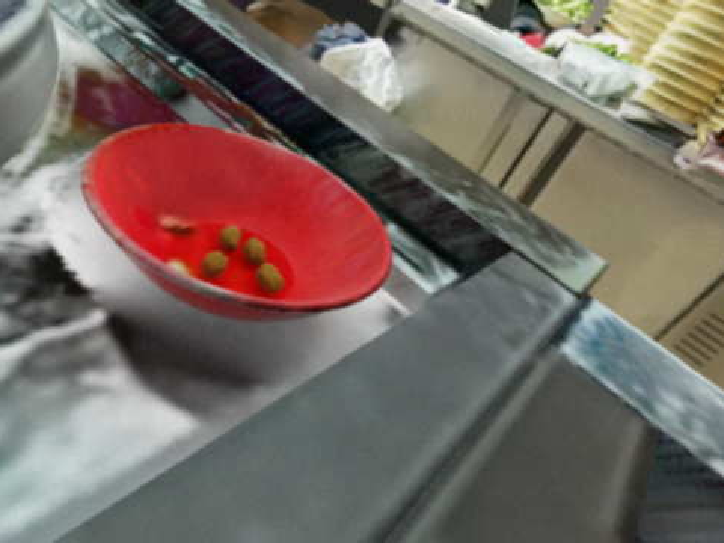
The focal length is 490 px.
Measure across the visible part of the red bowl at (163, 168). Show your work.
Physical size ≈ 13.6 cm
Edges: (81, 169), (384, 282)
Size in pixels = √((384 - 81)² + (282 - 169)²) = 323 px
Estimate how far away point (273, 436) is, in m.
0.135
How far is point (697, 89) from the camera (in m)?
1.415
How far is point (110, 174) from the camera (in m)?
0.225
